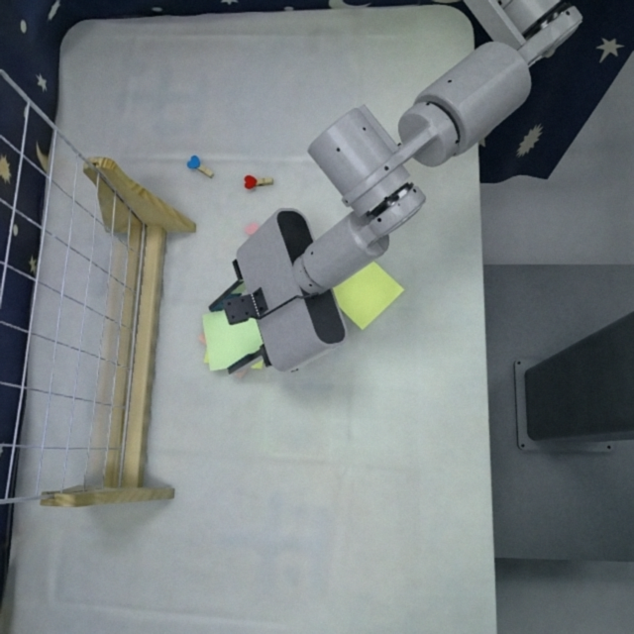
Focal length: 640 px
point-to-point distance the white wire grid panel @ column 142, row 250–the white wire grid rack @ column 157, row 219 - 4.6 cm
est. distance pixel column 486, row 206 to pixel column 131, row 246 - 104.8 cm
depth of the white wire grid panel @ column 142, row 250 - 85.0 cm
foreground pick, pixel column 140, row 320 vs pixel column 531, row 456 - pixel column 140, row 320
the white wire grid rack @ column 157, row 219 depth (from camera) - 84.0 cm
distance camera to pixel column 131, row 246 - 86.0 cm
